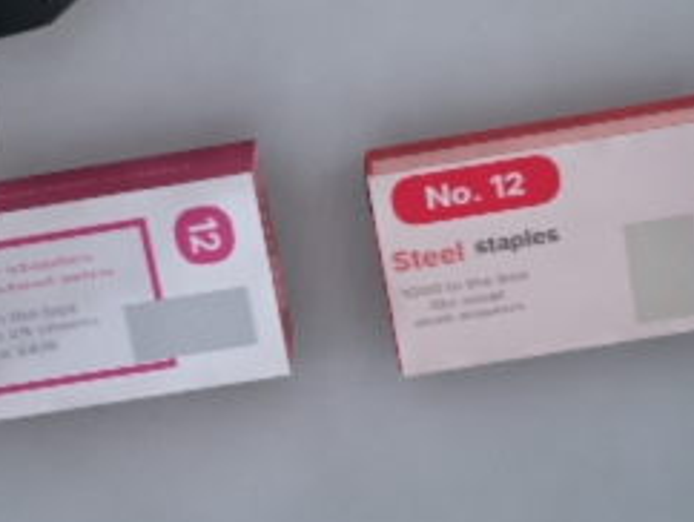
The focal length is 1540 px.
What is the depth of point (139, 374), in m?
0.252
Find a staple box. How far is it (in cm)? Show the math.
Location: (592, 250)
Edges: (539, 120), (575, 349)
Size in pixels = √((575 - 539)² + (349 - 120)²) = 232 px
Physical size ≈ 3.8 cm
Depth = focal length · physical size / size in pixels = 1540 · 3.8 / 232 = 25.2 cm
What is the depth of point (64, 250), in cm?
24.6
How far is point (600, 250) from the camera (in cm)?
24.9
